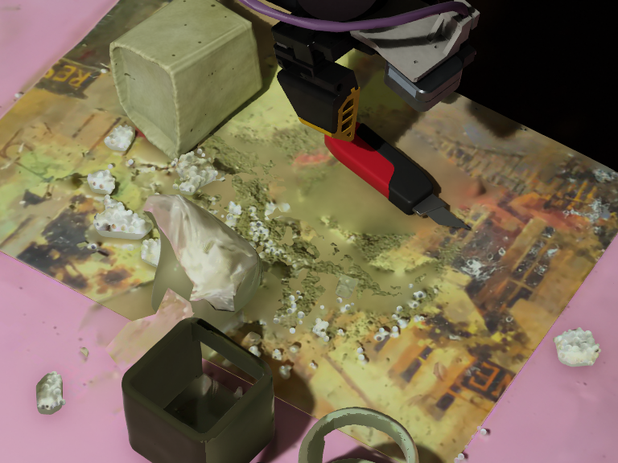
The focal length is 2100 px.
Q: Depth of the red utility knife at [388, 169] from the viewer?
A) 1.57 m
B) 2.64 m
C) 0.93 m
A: A) 1.57 m
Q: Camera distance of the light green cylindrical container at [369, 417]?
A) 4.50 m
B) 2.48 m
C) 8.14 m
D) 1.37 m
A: D) 1.37 m
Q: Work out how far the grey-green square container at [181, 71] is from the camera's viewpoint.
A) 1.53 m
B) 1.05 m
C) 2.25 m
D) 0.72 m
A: A) 1.53 m
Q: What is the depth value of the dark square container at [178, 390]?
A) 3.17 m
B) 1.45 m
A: B) 1.45 m
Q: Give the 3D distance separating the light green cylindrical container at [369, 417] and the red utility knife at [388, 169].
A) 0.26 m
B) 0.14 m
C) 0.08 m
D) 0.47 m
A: A) 0.26 m
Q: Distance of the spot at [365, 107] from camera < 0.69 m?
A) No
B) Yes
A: A) No
